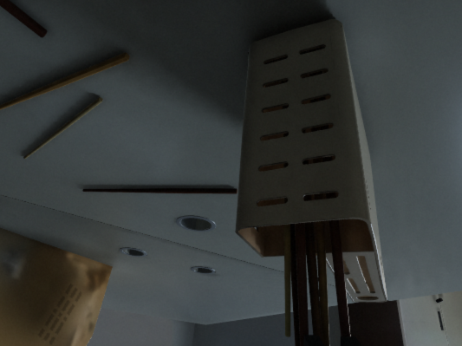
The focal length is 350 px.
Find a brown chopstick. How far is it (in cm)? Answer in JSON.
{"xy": [165, 191], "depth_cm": 53.0}
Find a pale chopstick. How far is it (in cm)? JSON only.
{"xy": [76, 118], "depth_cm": 39.4}
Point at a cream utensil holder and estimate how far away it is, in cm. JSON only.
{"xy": [257, 127], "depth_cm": 23.4}
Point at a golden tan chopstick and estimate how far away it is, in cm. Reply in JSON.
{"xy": [94, 70], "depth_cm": 32.6}
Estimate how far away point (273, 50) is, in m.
0.265
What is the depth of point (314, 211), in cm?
18.6
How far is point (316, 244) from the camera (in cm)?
22.7
